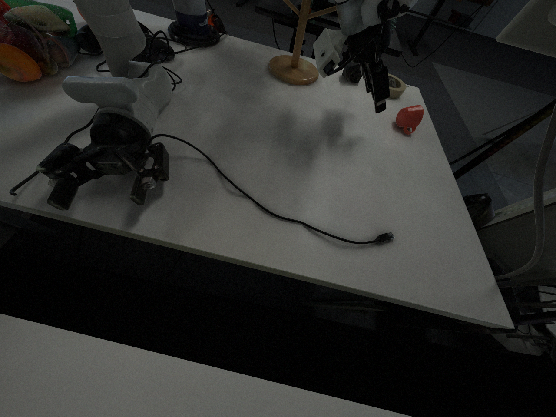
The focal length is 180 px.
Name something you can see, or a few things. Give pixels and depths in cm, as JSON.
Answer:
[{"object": "orange-red cup", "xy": [415, 115], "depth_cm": 46.9}, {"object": "black cable", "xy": [386, 236], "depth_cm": 31.2}]

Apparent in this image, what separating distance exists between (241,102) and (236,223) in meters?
0.341

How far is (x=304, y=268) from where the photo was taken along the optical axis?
274mm

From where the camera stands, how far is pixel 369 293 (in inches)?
10.81

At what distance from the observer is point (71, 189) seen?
246 millimetres

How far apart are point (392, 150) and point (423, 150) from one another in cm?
9.6

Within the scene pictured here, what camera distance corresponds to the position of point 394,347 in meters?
0.879

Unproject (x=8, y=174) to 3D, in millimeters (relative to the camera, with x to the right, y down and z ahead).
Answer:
(-424, -54, 279)

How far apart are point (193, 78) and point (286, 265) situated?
21.39 inches

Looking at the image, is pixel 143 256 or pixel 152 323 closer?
pixel 152 323

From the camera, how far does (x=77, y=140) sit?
12.94 inches

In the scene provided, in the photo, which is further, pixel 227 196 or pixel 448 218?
pixel 448 218

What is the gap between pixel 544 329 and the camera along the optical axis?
897mm

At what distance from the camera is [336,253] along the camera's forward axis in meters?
0.294

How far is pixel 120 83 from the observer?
251 mm

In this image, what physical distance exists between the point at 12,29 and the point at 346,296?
1.041 meters

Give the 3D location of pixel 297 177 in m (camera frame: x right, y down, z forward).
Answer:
(0.039, -0.063, 0.362)
